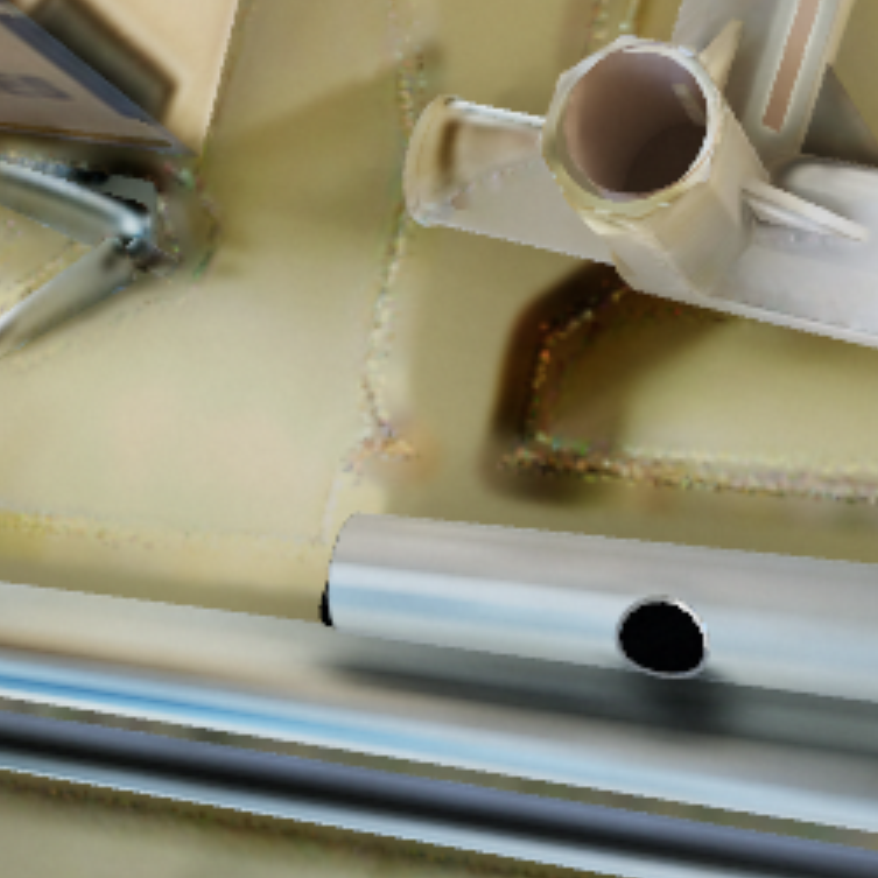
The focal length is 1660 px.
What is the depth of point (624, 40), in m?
0.231
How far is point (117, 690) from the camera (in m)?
0.280
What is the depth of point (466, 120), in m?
0.278
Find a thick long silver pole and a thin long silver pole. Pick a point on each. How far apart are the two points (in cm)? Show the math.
Thick long silver pole: pixel (313, 680), depth ≈ 26.8 cm
Thin long silver pole: pixel (480, 813), depth ≈ 26.6 cm
Difference across the image ≈ 3.4 cm
Depth difference = 26.8 - 26.6 = 0.2 cm
Total distance = sqrt(difference across the image^2 + depth difference^2) = sqrt(3.4^2 + 0.2^2) = 3.4 cm
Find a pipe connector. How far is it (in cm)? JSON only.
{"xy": [799, 204], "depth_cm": 24.2}
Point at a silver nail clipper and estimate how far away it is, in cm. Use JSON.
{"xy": [64, 190], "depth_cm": 32.0}
